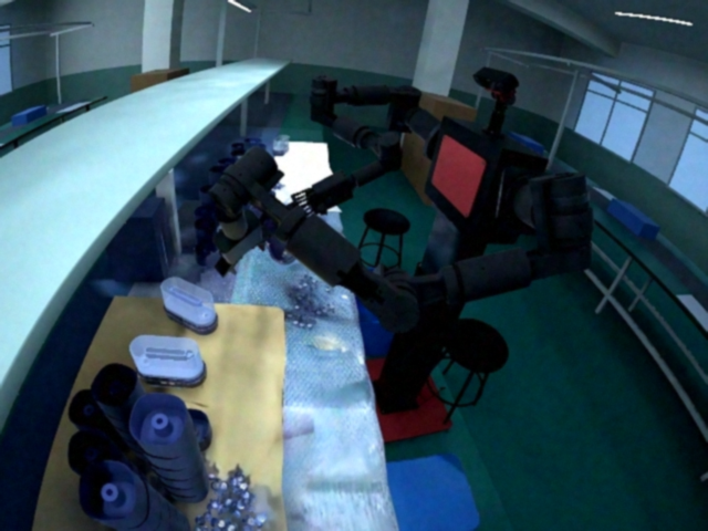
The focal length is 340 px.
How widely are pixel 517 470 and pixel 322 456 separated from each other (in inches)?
48.66

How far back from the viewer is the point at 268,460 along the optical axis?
577 mm

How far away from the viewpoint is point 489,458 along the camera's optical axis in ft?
4.415

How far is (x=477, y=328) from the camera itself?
1417 mm

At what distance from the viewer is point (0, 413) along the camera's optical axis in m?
0.119

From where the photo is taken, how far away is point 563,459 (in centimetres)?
133.2

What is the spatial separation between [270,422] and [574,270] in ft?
2.168

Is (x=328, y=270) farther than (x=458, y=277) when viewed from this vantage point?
No

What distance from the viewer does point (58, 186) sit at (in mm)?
341

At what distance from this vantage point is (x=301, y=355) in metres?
0.818

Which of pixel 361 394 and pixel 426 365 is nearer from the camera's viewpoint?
pixel 361 394

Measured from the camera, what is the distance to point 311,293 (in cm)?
100.7

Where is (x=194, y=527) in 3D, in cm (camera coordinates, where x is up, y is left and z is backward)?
(-46.5, 28.4, -43.2)

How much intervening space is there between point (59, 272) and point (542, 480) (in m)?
1.867

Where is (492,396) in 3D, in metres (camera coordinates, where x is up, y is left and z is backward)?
(-0.714, -0.757, -1.656)

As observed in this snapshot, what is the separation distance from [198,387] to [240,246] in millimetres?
342

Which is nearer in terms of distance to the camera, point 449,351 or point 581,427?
point 449,351

